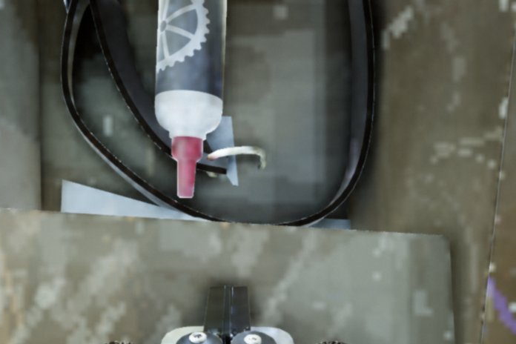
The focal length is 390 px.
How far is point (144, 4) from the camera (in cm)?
24.2
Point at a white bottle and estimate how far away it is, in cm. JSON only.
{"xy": [179, 23], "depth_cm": 20.4}
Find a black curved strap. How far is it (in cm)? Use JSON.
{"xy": [133, 90], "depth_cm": 22.9}
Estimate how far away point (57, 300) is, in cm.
13.8
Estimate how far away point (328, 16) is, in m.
0.245
